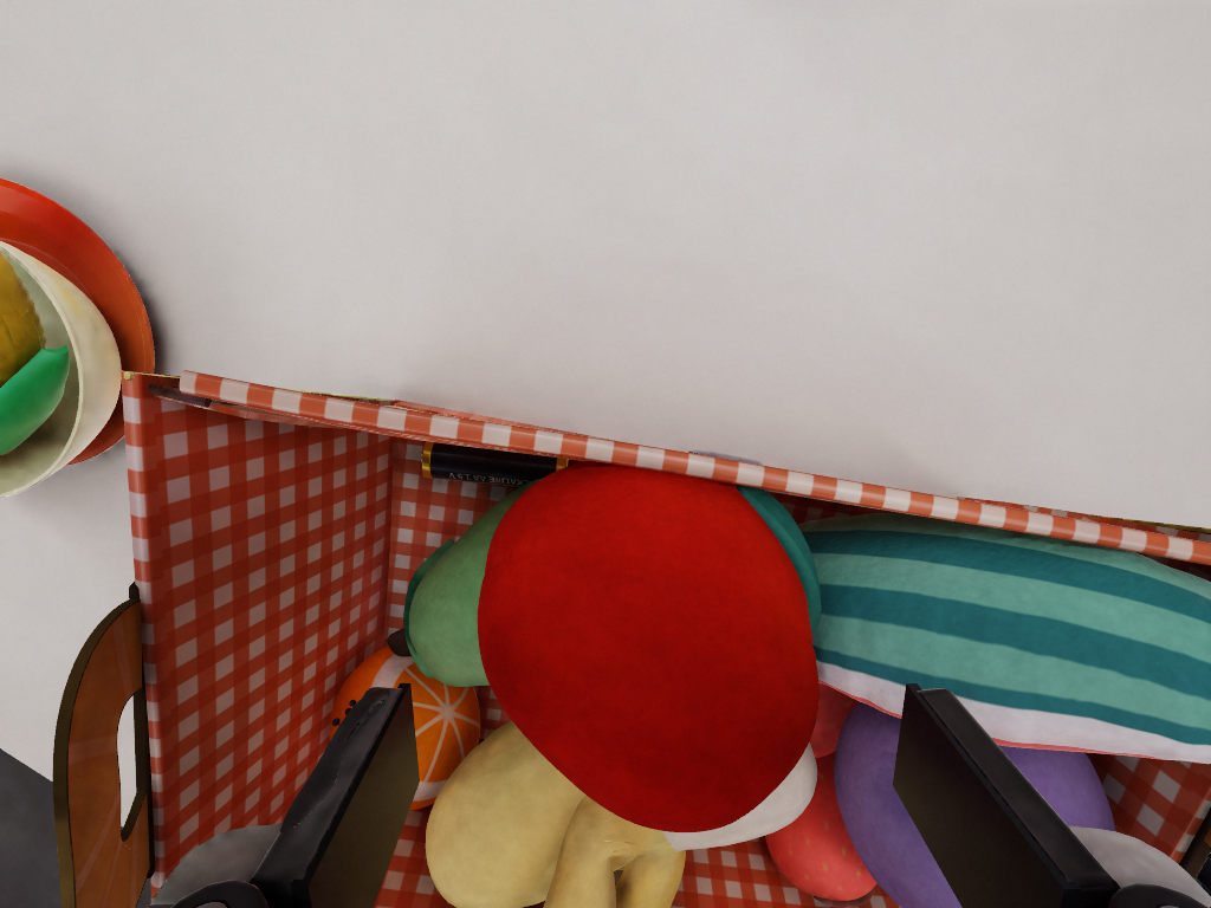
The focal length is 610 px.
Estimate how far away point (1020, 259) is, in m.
0.211
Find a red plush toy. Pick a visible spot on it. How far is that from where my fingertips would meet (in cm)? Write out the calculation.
Where the fingertips would meet: at (649, 684), depth ≈ 12.0 cm
Red plush toy: at (623, 565), depth ≈ 11.0 cm
Forward = object depth - fingertip depth = 11.0 - 12.0 = -1.0 cm
Right of the fingertips ≈ -0.5 cm
Down from the fingertips ≈ -2.5 cm
Straight-line distance = √(forward² + right² + down²) = √((-1.0)² + (-0.5)² + (-2.5)²) = 2.7 cm
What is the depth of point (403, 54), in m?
0.195
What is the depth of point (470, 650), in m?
0.184
